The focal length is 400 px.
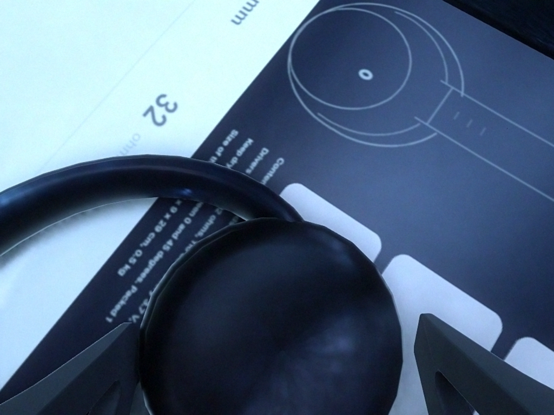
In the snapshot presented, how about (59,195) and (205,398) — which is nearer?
(205,398)

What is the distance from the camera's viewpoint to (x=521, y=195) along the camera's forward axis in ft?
0.496

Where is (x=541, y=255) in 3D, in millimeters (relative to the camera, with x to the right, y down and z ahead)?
(95, 17, 145)

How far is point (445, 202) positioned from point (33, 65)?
0.178 meters

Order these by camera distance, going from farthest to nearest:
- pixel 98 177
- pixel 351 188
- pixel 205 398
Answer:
pixel 351 188 > pixel 98 177 > pixel 205 398

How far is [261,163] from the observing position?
157mm

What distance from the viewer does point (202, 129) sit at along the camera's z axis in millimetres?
161

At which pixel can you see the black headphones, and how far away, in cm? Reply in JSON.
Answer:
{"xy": [217, 309], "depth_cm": 10.9}

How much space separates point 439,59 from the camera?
0.550 ft

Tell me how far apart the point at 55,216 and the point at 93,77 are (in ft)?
0.211

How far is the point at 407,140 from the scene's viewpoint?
15.8 cm

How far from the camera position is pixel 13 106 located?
0.549ft

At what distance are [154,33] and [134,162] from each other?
2.92 inches

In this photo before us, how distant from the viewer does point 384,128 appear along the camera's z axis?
0.523 feet

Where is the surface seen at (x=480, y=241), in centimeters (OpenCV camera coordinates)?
(7.4, 1.2, 14.7)

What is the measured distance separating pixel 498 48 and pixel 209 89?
0.397 ft

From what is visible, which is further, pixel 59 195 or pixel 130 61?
pixel 130 61

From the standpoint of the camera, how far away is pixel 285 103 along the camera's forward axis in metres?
0.163
